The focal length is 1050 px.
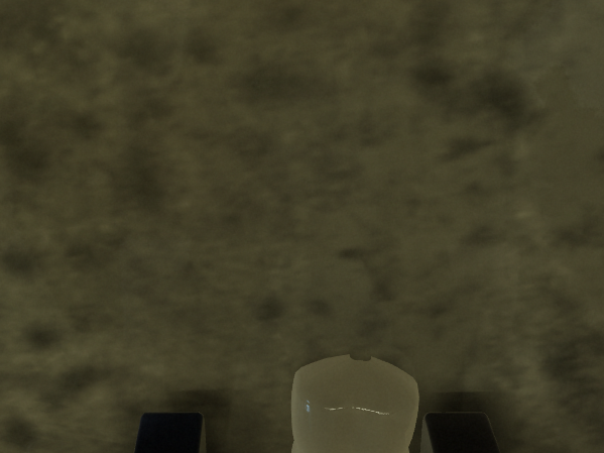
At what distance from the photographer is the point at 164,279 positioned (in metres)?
0.123

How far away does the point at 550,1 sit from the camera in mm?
110

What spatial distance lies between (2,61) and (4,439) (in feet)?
0.160

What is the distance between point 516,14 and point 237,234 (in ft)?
0.128

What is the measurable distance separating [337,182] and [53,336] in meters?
0.039

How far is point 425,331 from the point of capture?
12.5cm

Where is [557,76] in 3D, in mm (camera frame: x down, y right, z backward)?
(-16, 27, -113)

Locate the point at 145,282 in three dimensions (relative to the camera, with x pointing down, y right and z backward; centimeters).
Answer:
(0.7, -1.8, -12.3)

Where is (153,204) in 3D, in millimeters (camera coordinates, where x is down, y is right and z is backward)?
(-3, -17, -119)

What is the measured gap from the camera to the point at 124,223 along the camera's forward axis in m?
0.120

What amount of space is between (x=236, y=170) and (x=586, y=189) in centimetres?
3.9

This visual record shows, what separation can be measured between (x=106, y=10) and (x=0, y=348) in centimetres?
4.4

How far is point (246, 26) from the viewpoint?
0.112 metres

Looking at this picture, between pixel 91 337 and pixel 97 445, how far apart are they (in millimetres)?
15

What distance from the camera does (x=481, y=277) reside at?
12.2cm

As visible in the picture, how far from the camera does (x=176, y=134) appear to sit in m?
0.116

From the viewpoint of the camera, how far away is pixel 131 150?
0.117 m

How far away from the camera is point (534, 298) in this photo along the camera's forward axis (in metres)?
0.123
